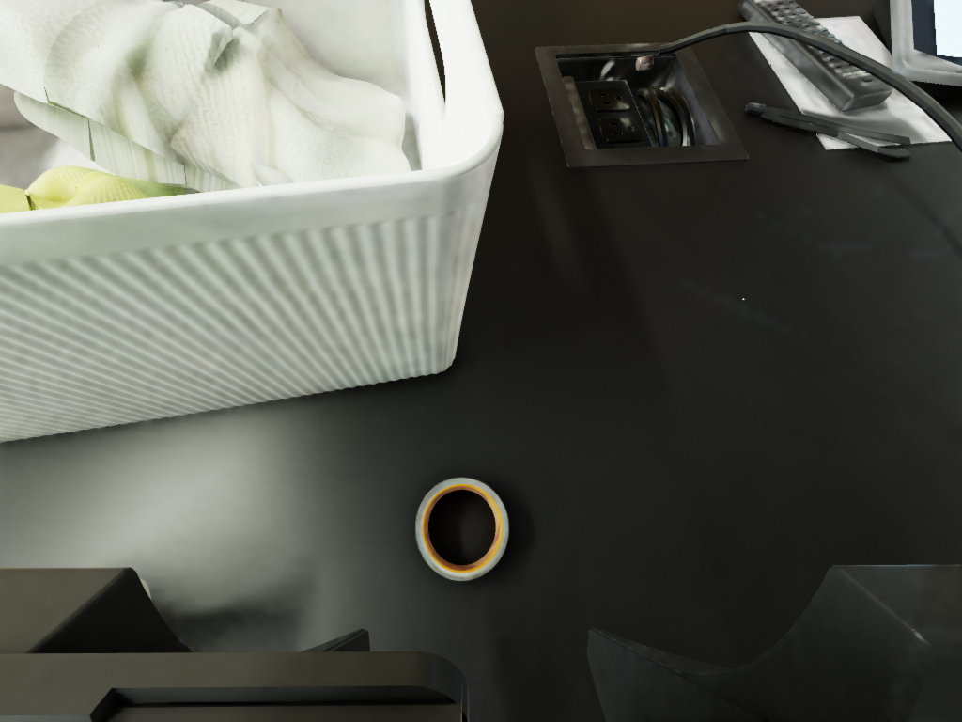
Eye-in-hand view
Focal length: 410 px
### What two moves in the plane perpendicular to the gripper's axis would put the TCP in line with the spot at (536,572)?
Right by 3.1 cm, then down by 3.4 cm.

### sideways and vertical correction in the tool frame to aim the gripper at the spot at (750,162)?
Right by 23.2 cm, then up by 19.8 cm.

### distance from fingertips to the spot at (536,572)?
8.0 cm.

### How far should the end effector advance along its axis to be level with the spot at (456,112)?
7.3 cm.

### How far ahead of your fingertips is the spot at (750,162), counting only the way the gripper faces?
26.8 cm.

